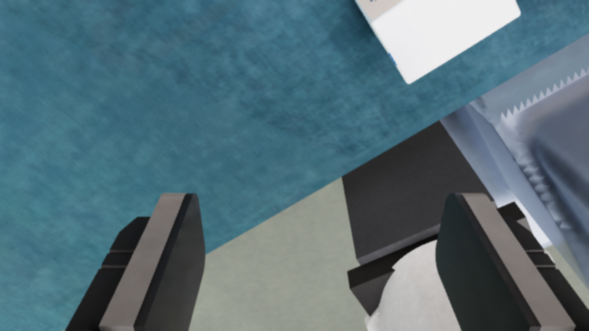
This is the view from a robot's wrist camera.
### Gripper needs to go left or right to reach the spot at pixel [353, 110]?
Should be right.

### Gripper needs to go left or right to reach the spot at pixel [459, 103]?
Should be right.

### Gripper needs to go left or right to reach the spot at pixel [41, 87]?
Should be left.

### How deep is the spot at pixel [353, 110] relative to the fingertips, in the gripper's pointing direction?
0.250 m from the fingertips.

### With 0.1 m more along my pointing direction, would I still be short of the spot at pixel [41, 87]?
yes

### How much reach is still needed along the approach axis to get level with the spot at pixel [459, 103]?
0.252 m forward.

